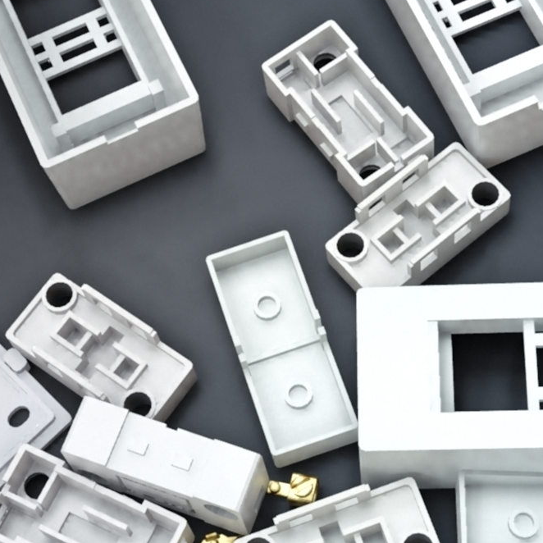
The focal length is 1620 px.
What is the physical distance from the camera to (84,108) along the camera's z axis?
1.185 ft

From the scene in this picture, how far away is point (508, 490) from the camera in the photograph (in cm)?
32.3

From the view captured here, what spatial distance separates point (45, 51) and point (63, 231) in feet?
0.155

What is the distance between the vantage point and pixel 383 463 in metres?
0.316

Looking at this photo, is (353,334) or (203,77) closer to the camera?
(353,334)

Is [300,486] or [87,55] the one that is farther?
[87,55]

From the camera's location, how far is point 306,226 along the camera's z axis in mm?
355

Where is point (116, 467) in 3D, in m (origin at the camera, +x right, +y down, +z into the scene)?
(-0.030, 0.038, 0.317)

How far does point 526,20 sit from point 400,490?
117 mm

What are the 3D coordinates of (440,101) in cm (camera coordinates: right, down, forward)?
(3.8, -3.8, 36.3)

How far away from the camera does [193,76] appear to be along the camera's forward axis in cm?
37.2

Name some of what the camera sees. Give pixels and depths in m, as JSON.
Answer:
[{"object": "white rectangular cover", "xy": [268, 276], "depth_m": 0.348}]

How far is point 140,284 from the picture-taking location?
35.3cm

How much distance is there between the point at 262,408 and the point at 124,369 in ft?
0.101

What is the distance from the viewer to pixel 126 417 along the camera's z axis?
321mm

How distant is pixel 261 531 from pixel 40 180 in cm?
10.0

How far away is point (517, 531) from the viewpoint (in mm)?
317

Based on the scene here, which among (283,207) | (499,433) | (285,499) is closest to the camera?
(499,433)
